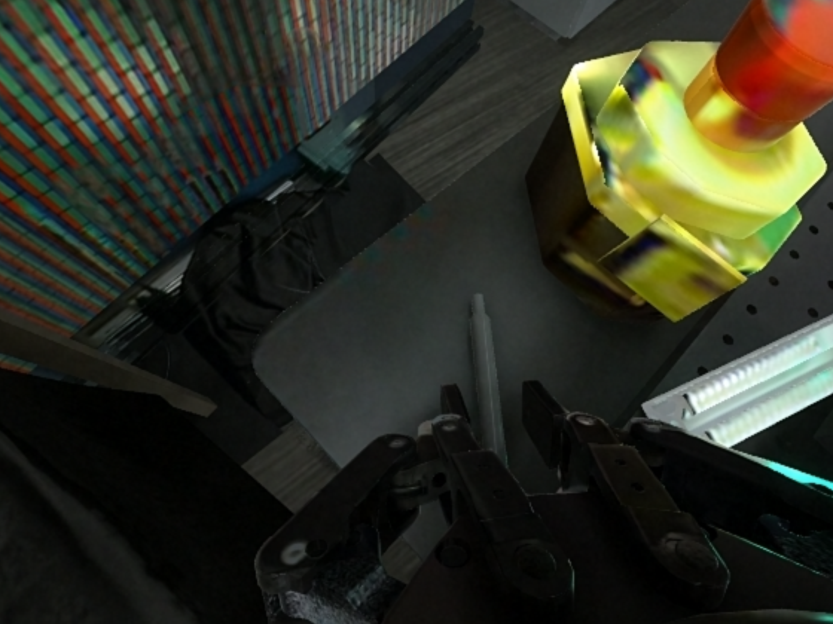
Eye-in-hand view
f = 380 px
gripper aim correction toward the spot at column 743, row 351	right: 133 mm, up: 18 mm
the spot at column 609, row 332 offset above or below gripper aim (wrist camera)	up: 25 mm
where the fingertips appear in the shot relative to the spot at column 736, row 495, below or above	above
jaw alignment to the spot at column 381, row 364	left: 50 mm, up: 13 mm
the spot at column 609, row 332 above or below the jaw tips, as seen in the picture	above
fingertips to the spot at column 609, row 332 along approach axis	42 mm
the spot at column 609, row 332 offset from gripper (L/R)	right: 72 mm
